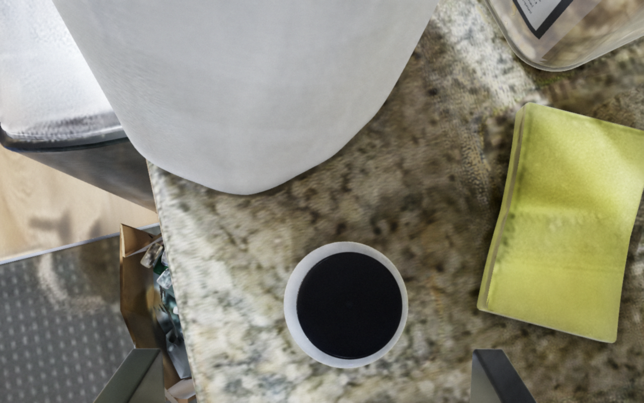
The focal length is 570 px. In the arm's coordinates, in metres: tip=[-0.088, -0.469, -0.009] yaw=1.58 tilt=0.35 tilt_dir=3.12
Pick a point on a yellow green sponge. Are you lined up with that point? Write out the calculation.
Yellow green sponge: pixel (582, 234)
Where the gripper would land: (317, 346)
Error right in the image ≈ 0.138 m
Error up in the image ≈ 0.051 m
Image right, in the arm's axes = (cos(yaw), sin(yaw)) = (cos(1.58), sin(1.58)) = (-0.009, 1.000)
Image up, in the arm's axes = (-sin(yaw), cos(yaw)) = (-1.000, -0.009)
Move = error right × image right + error up × image up = 0.138 × (-0.009, 1.000) + 0.051 × (-1.000, -0.009) = (-0.052, 0.138) m
Goal = tip + move = (-0.088, -0.469) + (-0.052, 0.138) = (-0.140, -0.331) m
Distance to move = √((-0.052)² + 0.138²) = 0.147 m
Lined up (within 0.02 m)? 0.147 ≥ 0.02, so no
